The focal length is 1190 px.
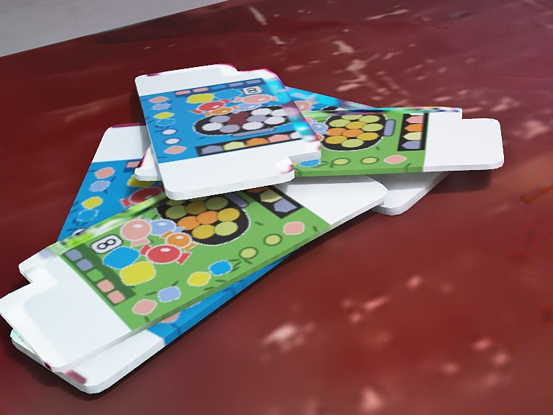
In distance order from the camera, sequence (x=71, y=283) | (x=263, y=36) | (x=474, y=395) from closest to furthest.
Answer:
(x=474, y=395)
(x=71, y=283)
(x=263, y=36)

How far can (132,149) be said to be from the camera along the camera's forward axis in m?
0.470

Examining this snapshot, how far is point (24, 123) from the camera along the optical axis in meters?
0.519

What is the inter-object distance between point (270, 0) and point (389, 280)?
25.4cm

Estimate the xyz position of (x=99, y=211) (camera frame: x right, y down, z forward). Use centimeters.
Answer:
(-6.5, 0.1, 43.5)

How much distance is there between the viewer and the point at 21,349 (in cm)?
37.0

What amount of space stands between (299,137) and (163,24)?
0.177m

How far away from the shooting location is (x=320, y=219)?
1.320ft

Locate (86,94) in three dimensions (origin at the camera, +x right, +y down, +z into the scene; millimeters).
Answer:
(-85, -51, 535)

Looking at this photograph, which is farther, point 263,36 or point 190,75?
point 263,36

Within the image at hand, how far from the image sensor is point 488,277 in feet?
1.229

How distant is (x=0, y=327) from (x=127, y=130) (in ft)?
0.392

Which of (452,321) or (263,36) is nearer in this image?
(452,321)

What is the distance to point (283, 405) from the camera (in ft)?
1.109

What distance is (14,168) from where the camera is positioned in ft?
1.590

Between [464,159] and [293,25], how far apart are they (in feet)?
0.581

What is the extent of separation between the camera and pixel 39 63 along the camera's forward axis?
573mm
